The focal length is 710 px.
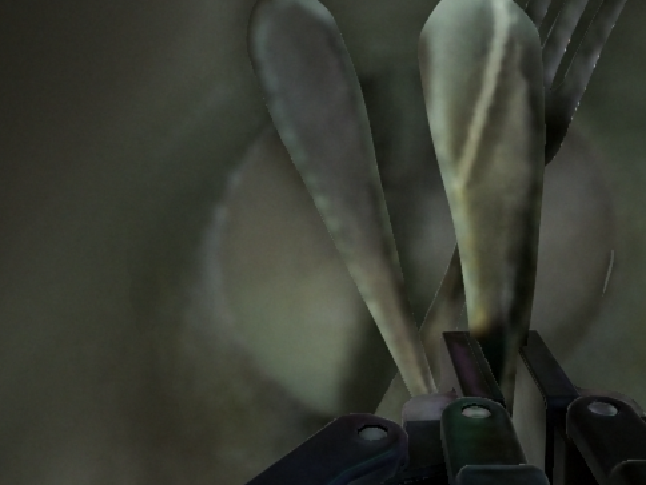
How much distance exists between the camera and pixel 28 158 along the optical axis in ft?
0.523

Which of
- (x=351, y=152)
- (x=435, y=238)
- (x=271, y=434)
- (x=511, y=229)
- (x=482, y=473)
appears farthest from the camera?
(x=271, y=434)

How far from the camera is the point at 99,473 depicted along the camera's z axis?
20.4cm

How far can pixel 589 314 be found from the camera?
0.233 meters

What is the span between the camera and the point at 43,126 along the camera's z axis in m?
0.157

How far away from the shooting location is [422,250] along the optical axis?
224mm

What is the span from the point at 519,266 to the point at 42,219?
11.3cm

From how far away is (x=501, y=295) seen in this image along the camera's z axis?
14.9cm

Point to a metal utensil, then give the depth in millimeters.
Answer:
(498,98), 140 millimeters

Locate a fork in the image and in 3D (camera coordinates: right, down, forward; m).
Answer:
(574, 86), at (0.057, -0.036, 0.161)

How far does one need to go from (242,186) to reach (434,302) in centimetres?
7.1

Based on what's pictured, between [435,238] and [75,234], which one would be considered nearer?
[75,234]

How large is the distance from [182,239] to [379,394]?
0.286 ft

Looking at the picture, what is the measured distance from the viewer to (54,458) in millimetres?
192

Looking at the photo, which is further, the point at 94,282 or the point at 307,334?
the point at 307,334

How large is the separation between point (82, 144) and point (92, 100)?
0.013m

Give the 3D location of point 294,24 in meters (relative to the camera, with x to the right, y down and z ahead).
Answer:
(-0.006, -0.050, 0.166)

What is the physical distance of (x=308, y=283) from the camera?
228 millimetres

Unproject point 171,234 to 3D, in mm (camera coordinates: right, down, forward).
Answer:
(-45, -2, 213)
